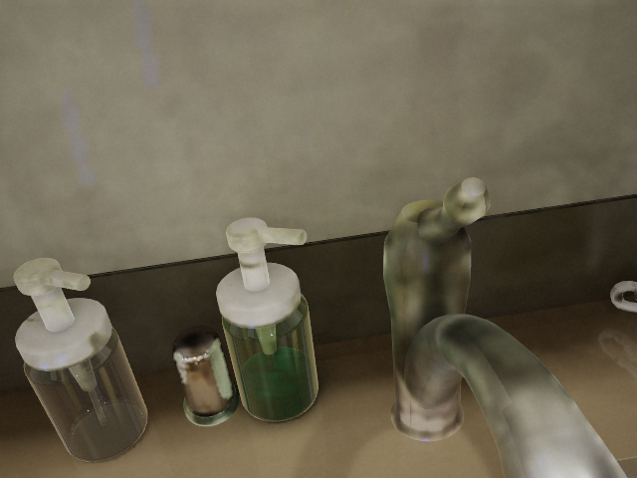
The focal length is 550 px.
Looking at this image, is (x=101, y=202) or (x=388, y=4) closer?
(x=388, y=4)

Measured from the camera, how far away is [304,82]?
1.204ft

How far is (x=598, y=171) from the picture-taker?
43.6 cm

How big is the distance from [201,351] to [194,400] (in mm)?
46

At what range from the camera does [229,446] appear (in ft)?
1.347

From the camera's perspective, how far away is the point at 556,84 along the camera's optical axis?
1.284 feet

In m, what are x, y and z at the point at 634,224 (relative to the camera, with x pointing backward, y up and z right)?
(-0.465, 0.012, 0.268)

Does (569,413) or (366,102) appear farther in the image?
(366,102)

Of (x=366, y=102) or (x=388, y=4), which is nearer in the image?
(x=388, y=4)

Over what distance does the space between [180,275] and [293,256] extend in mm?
90

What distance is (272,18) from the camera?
34.3 cm

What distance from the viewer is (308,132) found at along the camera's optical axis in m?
0.387

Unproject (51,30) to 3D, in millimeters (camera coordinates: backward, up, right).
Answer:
(-330, 125, -161)

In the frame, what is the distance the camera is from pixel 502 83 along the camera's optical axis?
38.6 cm

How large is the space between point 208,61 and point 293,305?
170mm

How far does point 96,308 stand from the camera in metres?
0.380

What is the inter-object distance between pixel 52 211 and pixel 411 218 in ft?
0.843
